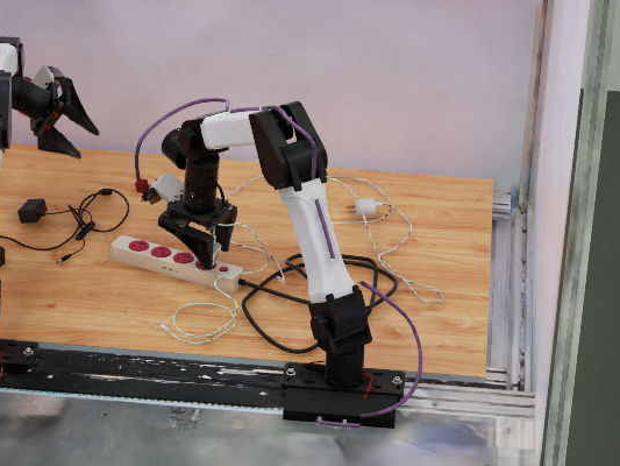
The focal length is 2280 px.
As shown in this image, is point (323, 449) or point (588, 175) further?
point (323, 449)

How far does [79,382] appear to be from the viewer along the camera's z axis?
3741 mm

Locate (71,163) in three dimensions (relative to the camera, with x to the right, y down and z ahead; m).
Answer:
(-0.461, -0.134, 4.414)

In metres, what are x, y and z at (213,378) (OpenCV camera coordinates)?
(-0.160, 0.239, 3.773)

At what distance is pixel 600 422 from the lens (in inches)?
199.29

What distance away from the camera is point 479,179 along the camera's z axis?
4.417m

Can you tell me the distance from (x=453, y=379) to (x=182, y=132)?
0.617 m

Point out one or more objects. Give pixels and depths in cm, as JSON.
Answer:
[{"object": "black power adapter box", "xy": [36, 207], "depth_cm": 419.0}, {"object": "white power strip", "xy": [143, 255], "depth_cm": 406.2}, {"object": "large adapter cable", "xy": [79, 219], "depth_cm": 417.6}, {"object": "power strip cable", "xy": [255, 286], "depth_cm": 400.8}]

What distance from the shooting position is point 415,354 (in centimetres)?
386.3

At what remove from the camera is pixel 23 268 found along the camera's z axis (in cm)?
406.3

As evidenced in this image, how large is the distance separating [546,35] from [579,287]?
1060 millimetres

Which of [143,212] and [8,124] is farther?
[143,212]

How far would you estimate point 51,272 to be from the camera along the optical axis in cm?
405.6

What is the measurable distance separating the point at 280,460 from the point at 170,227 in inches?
22.28

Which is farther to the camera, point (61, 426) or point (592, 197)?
point (61, 426)

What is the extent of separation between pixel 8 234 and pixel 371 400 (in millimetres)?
844

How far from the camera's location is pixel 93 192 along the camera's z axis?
4315mm

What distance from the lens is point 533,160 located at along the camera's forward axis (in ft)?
14.330
